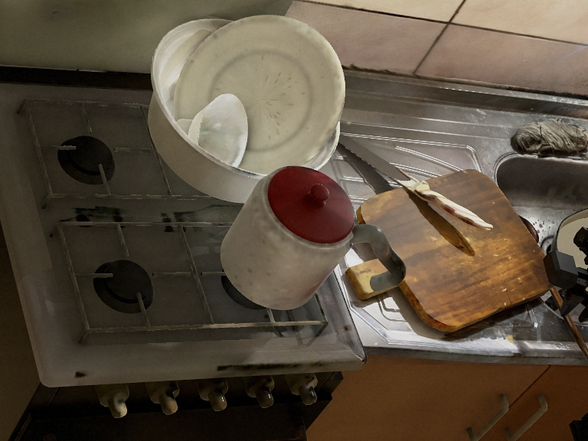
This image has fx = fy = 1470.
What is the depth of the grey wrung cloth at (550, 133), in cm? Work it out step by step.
Physical size ~ 6.1 cm
Opposite edges: (550, 153), (551, 119)
Size in the image = sqrt((551 - 550)**2 + (153 - 119)**2) = 34 px
Distance = focal length * physical size / size in the image = 1470 * 6.1 / 34 = 263.7 cm
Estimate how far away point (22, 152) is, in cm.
206.8
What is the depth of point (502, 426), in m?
2.521
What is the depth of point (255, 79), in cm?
219.3
